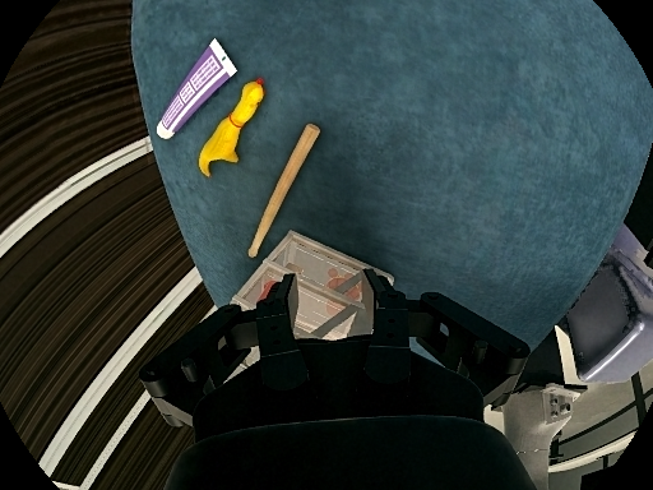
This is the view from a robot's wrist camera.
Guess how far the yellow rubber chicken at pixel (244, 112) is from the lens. Roughly 234 millimeters.
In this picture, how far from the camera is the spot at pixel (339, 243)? It's roughly 317 millimeters from the lens.
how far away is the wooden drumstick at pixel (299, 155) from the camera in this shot Roughly 249 millimeters from the viewpoint.
